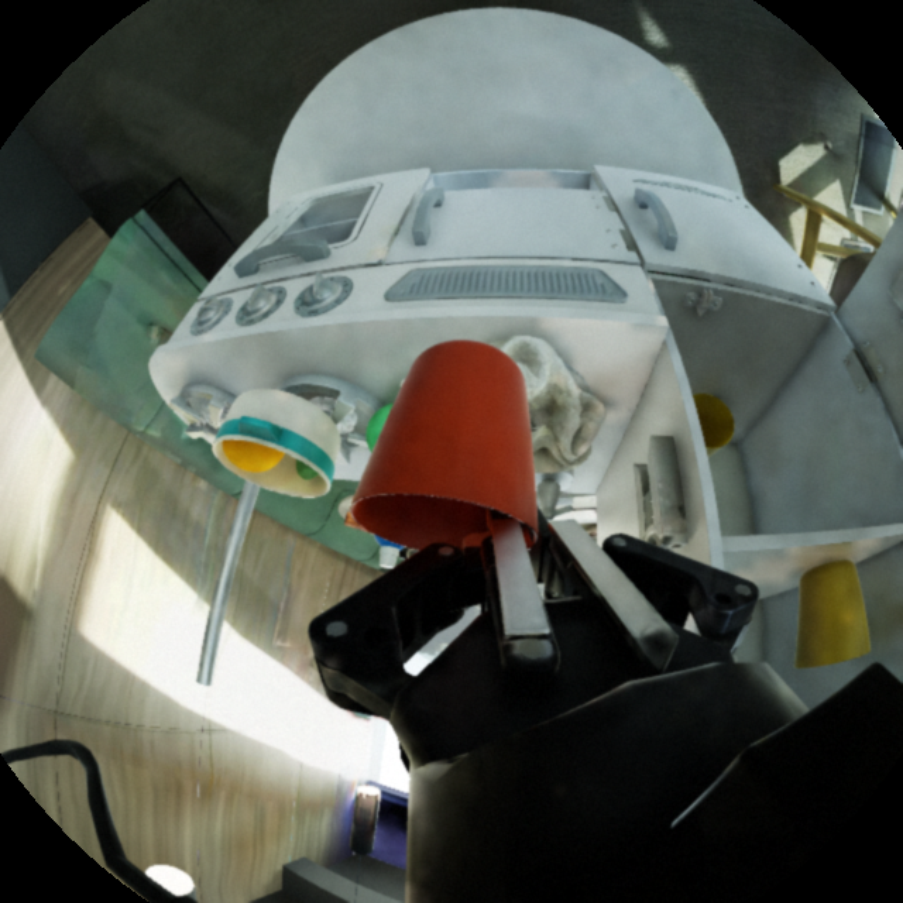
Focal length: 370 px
| jaw tip to the cream pot at [277, 415] distance (mm) | 223 |
